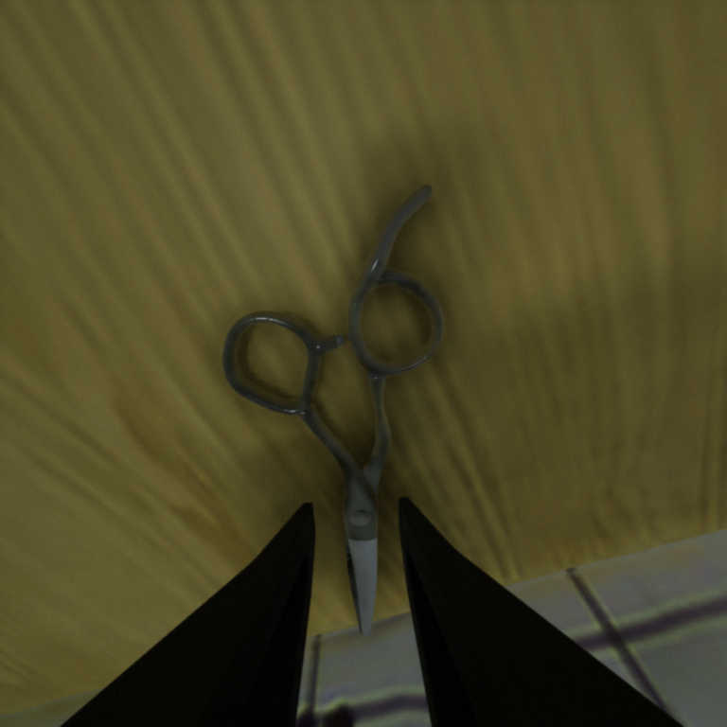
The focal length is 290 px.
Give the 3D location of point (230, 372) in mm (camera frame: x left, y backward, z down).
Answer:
(34, -75, 2)

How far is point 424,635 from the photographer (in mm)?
74

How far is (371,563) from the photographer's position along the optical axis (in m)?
0.11

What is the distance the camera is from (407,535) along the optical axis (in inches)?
3.26

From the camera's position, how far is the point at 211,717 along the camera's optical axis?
3.6cm

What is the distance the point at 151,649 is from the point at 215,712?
15 mm

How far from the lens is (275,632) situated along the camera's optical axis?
0.07 metres

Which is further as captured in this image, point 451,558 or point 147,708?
point 451,558

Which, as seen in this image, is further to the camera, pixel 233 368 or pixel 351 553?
pixel 351 553

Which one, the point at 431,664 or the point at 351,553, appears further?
the point at 351,553

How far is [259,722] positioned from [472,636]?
0.188 ft

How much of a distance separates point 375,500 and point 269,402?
4.8cm

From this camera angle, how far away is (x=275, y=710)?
0.07 metres

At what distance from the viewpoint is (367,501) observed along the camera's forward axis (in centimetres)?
9.4

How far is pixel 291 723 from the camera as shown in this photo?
66 mm

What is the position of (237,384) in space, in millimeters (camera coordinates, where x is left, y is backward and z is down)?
(33, -77, 6)

